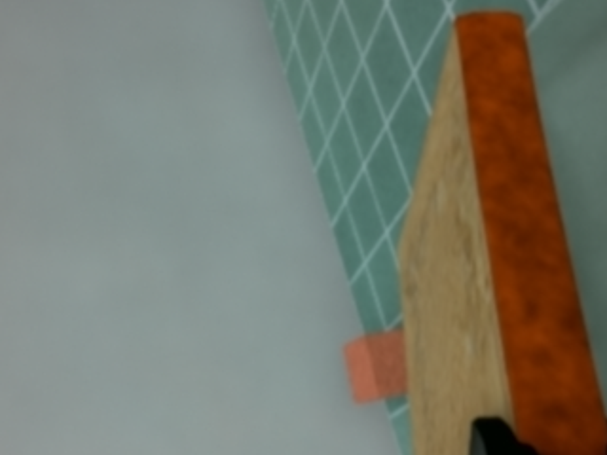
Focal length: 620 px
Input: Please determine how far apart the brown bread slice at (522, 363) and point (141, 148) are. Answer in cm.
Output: roughly 39.1 centimeters
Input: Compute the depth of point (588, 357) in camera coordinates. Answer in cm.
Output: Roughly 10.1 centimeters.
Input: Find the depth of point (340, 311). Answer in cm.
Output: Approximately 42.2 centimeters.
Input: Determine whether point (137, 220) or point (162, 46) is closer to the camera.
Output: That would be point (137, 220).
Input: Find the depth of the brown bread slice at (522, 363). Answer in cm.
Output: 10.0 centimeters.
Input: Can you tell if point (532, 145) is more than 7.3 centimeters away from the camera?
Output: Yes.
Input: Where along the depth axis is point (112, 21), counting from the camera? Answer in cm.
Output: It's roughly 50.7 centimeters from the lens.
